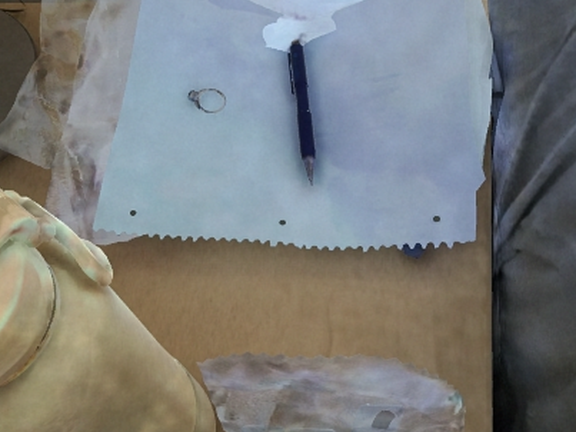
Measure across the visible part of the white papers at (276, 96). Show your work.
True size ≈ 27.6 cm
Edge pixels: (126, 85), (490, 113)
Size in the image = √((490 - 126)² + (113 - 85)²) = 365 px
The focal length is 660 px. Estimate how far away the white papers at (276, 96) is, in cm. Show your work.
Depth = focal length × true size / size in the image = 660 × 27.6 / 365 = 49.9 cm
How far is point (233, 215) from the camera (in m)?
0.470
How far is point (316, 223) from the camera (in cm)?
46.3
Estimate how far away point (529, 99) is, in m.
0.424
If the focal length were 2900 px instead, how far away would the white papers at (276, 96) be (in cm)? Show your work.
Depth = focal length × true size / size in the image = 2900 × 27.6 / 365 = 219.3 cm
